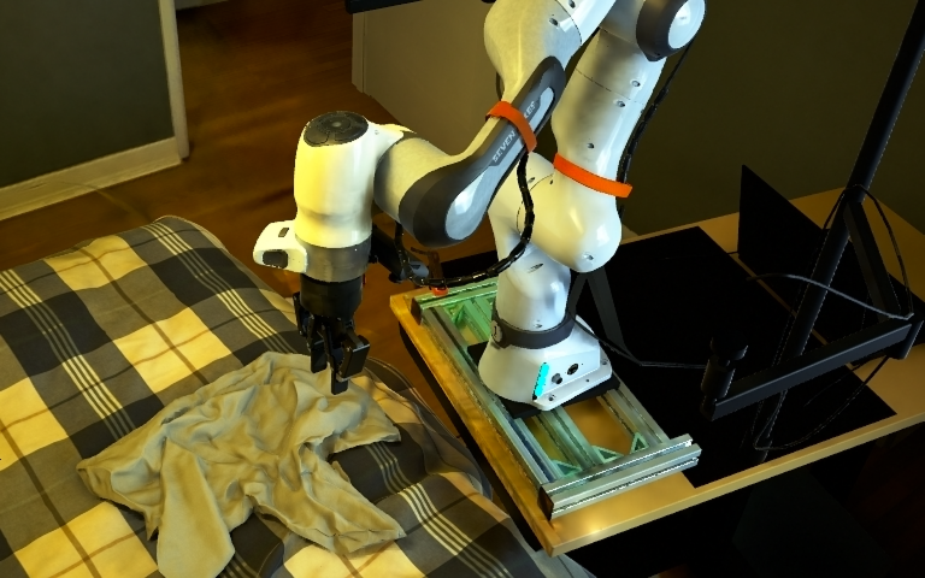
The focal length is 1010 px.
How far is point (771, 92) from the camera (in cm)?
257.0
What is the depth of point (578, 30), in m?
1.179
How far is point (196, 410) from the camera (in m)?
1.685
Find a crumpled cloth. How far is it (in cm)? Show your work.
Pixel: (265, 408)
Opposite edges: (90, 491), (400, 436)
Apparent size = √((400 - 90)² + (491 - 436)²) = 315 px
Actual size ≈ 49.6 cm
Depth = focal length · actual size / apparent size = 1010 · 49.6 / 315 = 159.0 cm
